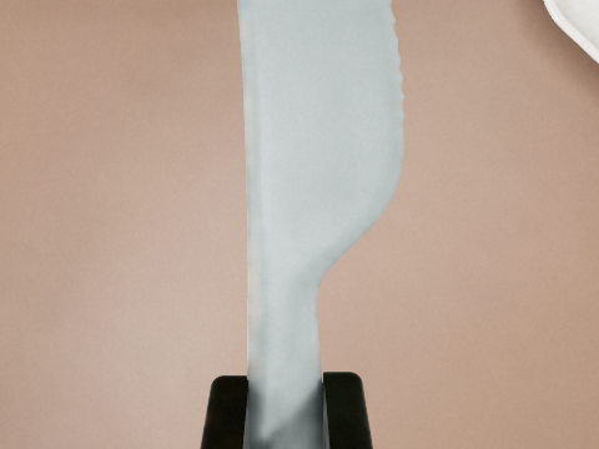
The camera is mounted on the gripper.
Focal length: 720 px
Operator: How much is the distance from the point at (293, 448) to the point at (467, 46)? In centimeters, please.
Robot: roughly 23.9cm
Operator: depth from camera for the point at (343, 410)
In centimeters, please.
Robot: roughly 10.8cm
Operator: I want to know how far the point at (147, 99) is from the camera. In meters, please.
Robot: roughly 0.322m
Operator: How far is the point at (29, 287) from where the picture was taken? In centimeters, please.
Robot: roughly 35.6cm
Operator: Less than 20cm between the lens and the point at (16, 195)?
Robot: nope
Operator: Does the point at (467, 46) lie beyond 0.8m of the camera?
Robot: nope
